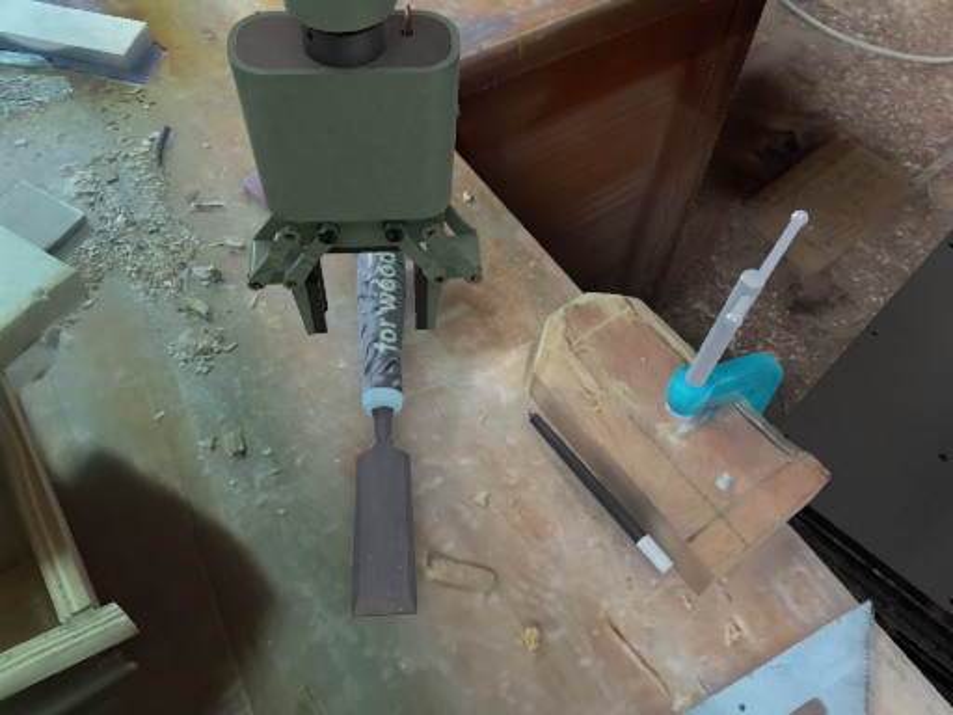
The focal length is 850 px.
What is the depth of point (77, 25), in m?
0.738
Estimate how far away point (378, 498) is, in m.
0.512
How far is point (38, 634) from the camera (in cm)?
42.7
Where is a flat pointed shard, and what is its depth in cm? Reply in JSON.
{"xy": [19, 58], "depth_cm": 73.5}
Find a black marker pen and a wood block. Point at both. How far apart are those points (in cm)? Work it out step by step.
Black marker pen: pixel (620, 511), depth ≈ 51.6 cm
Wood block: pixel (618, 345), depth ≈ 55.2 cm
Gap across the image ≈ 10.1 cm
Depth gap = 55.2 − 51.6 = 3.6 cm
Straight-line distance = √(gap across the image² + depth gap²) = √(10.1² + 3.6²) = 10.7 cm
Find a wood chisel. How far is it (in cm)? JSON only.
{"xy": [384, 466], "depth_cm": 52.2}
